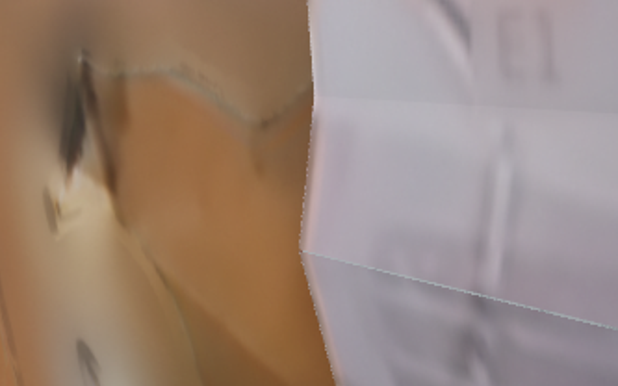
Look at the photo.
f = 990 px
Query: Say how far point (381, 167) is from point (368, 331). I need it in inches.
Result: 1 inch
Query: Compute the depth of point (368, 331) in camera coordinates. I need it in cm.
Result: 17 centimeters
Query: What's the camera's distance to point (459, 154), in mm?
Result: 145 millimeters
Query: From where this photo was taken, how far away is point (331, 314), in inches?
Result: 7 inches
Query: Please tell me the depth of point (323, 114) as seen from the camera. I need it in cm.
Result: 17 centimeters
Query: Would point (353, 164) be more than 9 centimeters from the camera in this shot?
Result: yes
